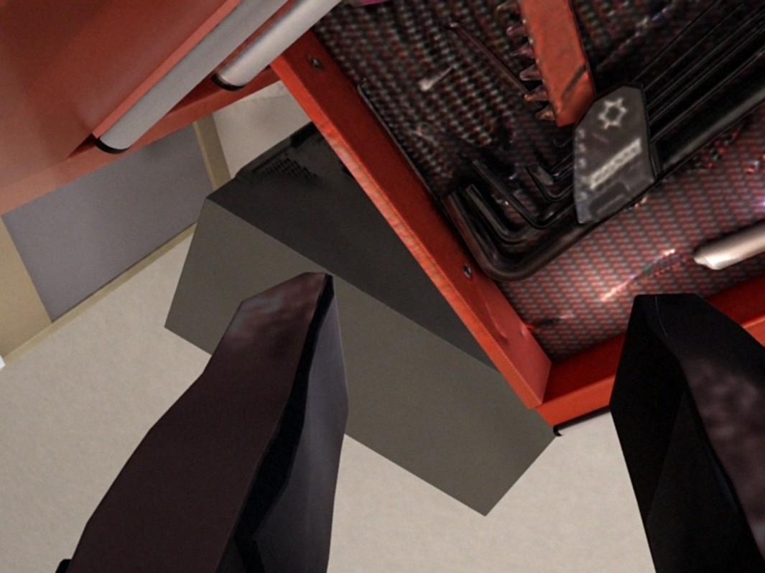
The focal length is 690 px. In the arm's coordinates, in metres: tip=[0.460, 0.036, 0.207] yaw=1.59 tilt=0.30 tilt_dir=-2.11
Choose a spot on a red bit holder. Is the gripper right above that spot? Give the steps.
Red bit holder: pixel (550, 25)
Going straight down, the gripper lands at: (598, 71)
Offset right in the picture ≈ -0.017 m
Offset up in the picture ≈ 0.017 m
Picture right, in the arm's axes = (cos(yaw), sin(yaw)) = (cos(1.59), sin(1.59)) = (-0.019, 1.000)
Picture up, in the arm's axes = (-sin(yaw), cos(yaw)) = (-1.000, -0.019)
Move = offset right · picture right + offset up · picture up = -0.017 · (-0.019, 1.000) + 0.017 · (-1.000, -0.019) = (-0.017, -0.017) m
New position = tip + move = (0.460, 0.036) + (-0.017, -0.017) = (0.443, 0.019) m
Length of the move = √((-0.017)² + (-0.017)²) = 0.024 m
Lined up (within 0.02 m)? 0.024 ≥ 0.02, so no
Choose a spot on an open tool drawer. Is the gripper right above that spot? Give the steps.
Open tool drawer: pixel (508, 342)
Going straight down, the gripper lands at: (598, 71)
Offset right in the picture ≈ -0.025 m
Offset up in the picture ≈ -0.110 m
Picture right, in the arm's axes = (cos(yaw), sin(yaw)) = (cos(1.59), sin(1.59)) = (-0.019, 1.000)
Picture up, in the arm's axes = (-sin(yaw), cos(yaw)) = (-1.000, -0.019)
Move = offset right · picture right + offset up · picture up = -0.025 · (-0.019, 1.000) + (-0.110) · (-1.000, -0.019) = (0.110, -0.023) m
New position = tip + move = (0.460, 0.036) + (0.110, -0.023) = (0.570, 0.013) m
Length of the move = √(0.110² + (-0.023)²) = 0.112 m
Lined up (within 0.02 m)? 0.112 ≥ 0.02, so no
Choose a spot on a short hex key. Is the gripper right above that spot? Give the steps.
Short hex key: pixel (475, 42)
Going straight down, the gripper lands at: (598, 71)
Offset right in the picture ≈ -0.046 m
Offset up in the picture ≈ 0.008 m
Picture right, in the arm's axes = (cos(yaw), sin(yaw)) = (cos(1.59), sin(1.59)) = (-0.019, 1.000)
Picture up, in the arm's axes = (-sin(yaw), cos(yaw)) = (-1.000, -0.019)
Move = offset right · picture right + offset up · picture up = -0.046 · (-0.019, 1.000) + 0.008 · (-1.000, -0.019) = (-0.007, -0.046) m
New position = tip + move = (0.460, 0.036) + (-0.007, -0.046) = (0.453, -0.010) m
Length of the move = √((-0.007)² + (-0.046)²) = 0.047 m
Lined up (within 0.02 m)? 0.047 ≥ 0.02, so no
